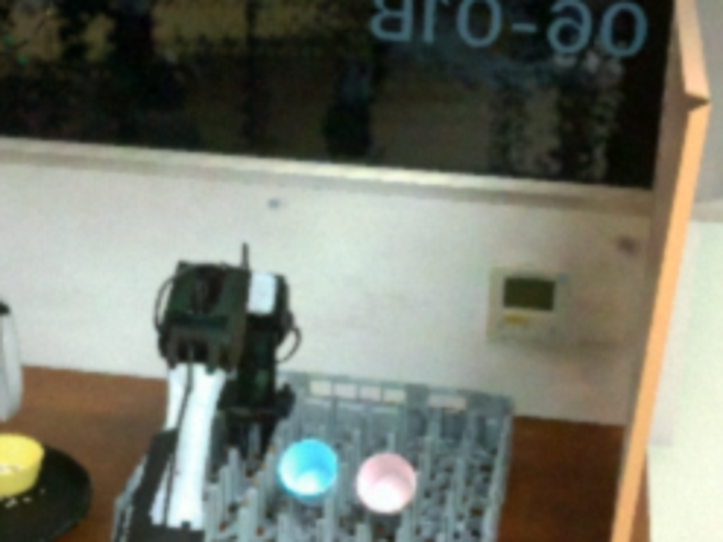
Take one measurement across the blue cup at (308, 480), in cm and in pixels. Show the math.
Real size ≈ 9.0 cm
Edge pixels: (308, 439), (308, 506)
Apparent size = 506 − 439 = 67 px
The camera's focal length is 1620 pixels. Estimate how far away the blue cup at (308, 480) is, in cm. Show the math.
Depth = focal length × real size ÷ apparent size = 1620 × 9.0 ÷ 67 = 217.6 cm
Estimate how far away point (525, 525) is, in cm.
231.8
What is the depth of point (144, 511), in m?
1.919
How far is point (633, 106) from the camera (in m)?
2.482
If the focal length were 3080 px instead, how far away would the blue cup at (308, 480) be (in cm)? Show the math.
Depth = focal length × real size ÷ apparent size = 3080 × 9.0 ÷ 67 = 413.7 cm
